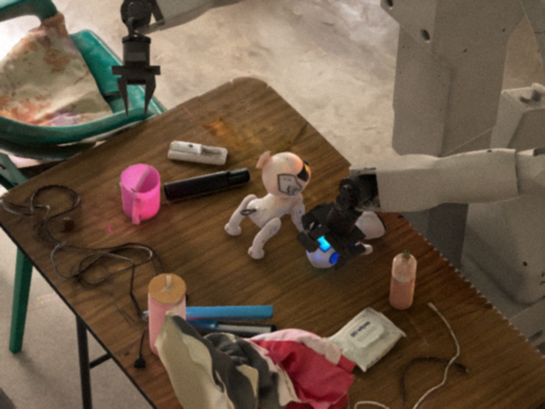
* **line length the pink plastic mug at (149, 200) to the white wet wipes pack at (361, 346):** 0.56 m.
* **the pink plastic mug at (149, 200) breadth:** 0.08 m.
* **depth to the hair straightener cord at (83, 279):** 4.46 m.
* **the pink bottle at (407, 266) aperture needed:** 0.05 m.
* **object length the pink plastic mug at (149, 200):** 0.12 m.
